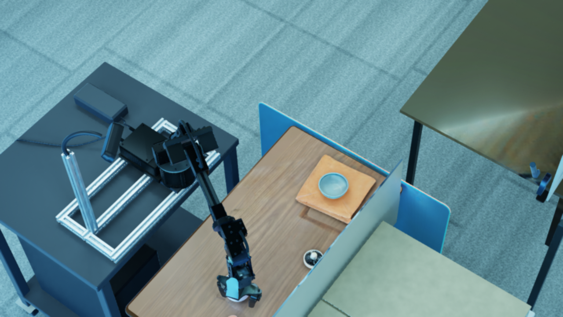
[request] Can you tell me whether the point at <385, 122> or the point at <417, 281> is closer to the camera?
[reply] the point at <417, 281>
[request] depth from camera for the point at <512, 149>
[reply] 2.32 meters
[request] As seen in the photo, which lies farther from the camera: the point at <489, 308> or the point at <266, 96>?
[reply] the point at <266, 96>
